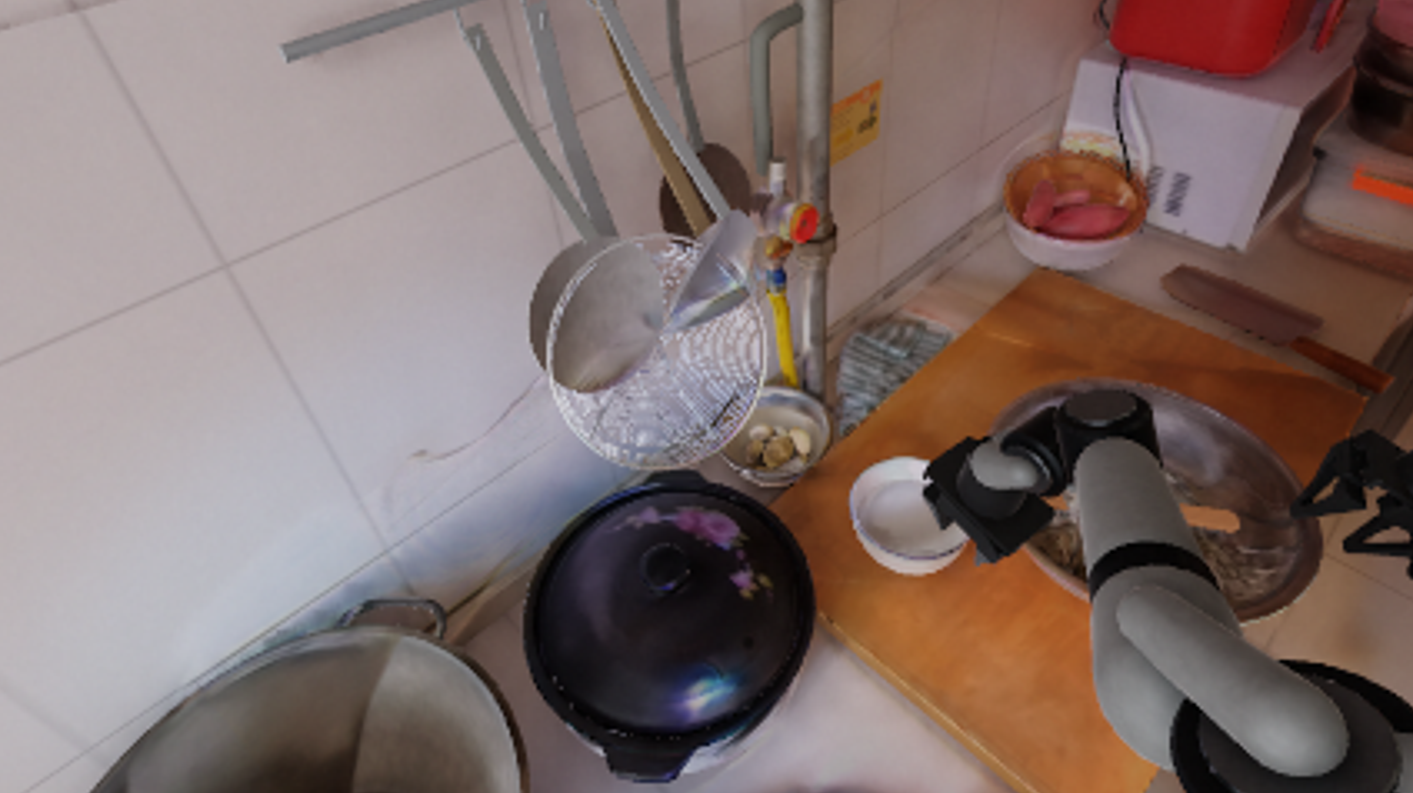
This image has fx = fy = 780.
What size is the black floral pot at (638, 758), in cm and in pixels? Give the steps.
Physical size: about 27.7 cm
Edge pixels: (569, 726), (779, 516)
Size in pixels = sqrt((779 - 569)^2 + (726 - 516)^2) = 297 px
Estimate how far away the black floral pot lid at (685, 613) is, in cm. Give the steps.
Physical size: about 24.9 cm
Edge pixels: (540, 613), (802, 613)
Size in pixels = 802 - 540 = 262 px
Depth = focal length * physical size / size in pixels = 780 * 24.9 / 262 = 74.1 cm
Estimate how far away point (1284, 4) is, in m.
1.111
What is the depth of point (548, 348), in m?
0.623
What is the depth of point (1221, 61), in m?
1.166
